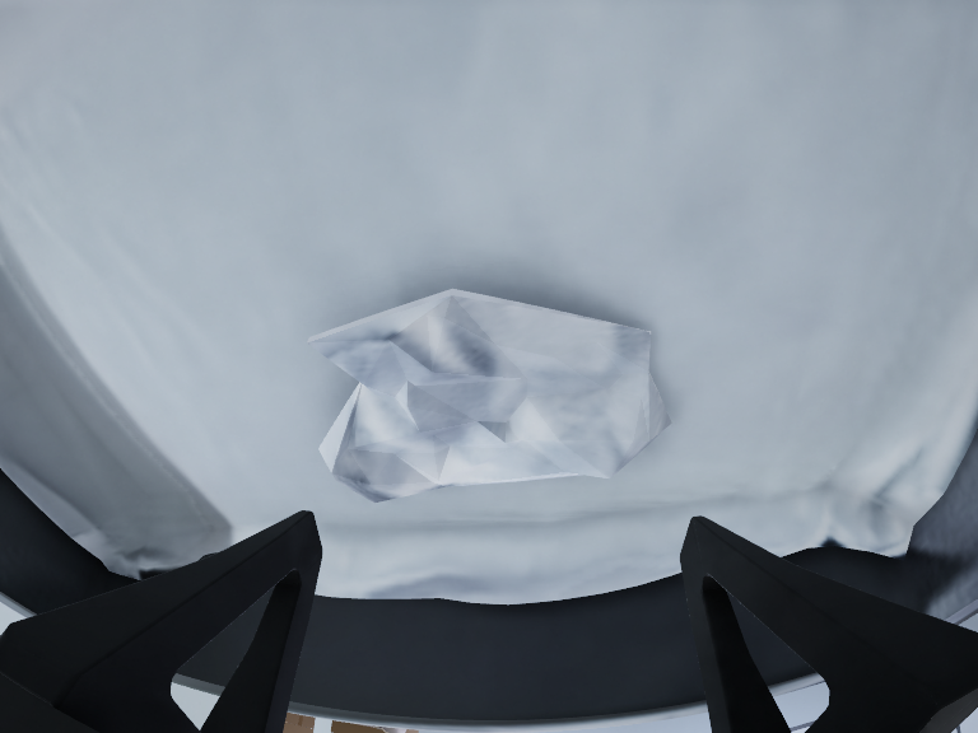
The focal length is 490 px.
In this image, is the crumpled white sheet less than 6.7cm from the tips of the fingers?
=> yep
Tell me the sideways offset of the surface at (679, 479) relative to the end effector. Give it in cm.
=> right: 6.8cm
Which way to the surface at (811, 309) from the tool tip, left or right?
=> right
